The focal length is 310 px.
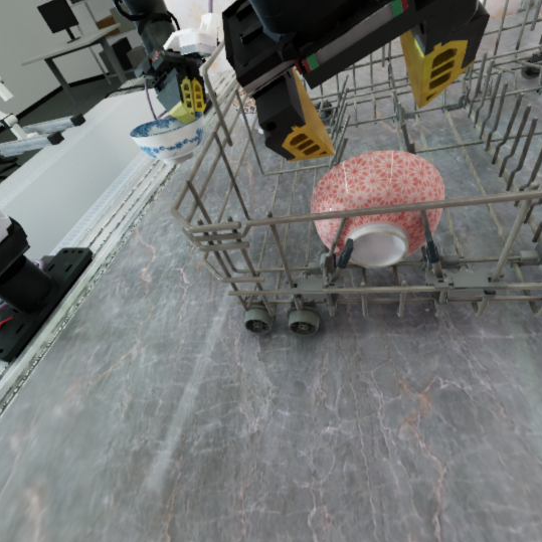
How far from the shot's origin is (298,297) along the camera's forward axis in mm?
277

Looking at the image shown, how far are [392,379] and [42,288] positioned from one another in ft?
1.53

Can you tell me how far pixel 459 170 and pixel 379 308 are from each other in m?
0.25

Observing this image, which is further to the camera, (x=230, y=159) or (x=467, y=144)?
(x=230, y=159)

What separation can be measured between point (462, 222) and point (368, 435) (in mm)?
264

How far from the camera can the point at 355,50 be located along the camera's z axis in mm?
135

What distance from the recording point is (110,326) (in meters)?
0.40

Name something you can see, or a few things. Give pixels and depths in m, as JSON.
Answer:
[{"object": "grey wire dish rack", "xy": [300, 319], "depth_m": 0.300}]

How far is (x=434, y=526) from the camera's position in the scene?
21.1 cm

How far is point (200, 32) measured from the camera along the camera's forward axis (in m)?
0.42

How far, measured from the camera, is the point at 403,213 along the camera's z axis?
250 millimetres

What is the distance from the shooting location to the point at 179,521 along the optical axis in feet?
0.80

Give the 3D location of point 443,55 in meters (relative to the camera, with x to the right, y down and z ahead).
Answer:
(0.085, -0.106, 0.159)

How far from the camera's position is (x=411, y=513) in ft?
0.72

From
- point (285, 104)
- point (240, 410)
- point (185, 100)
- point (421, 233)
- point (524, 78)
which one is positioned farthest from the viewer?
point (524, 78)

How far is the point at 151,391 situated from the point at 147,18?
0.53 metres

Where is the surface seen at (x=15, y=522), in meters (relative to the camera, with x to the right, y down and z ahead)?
(-0.230, 0.226, 0.270)

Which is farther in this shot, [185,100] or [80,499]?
[185,100]
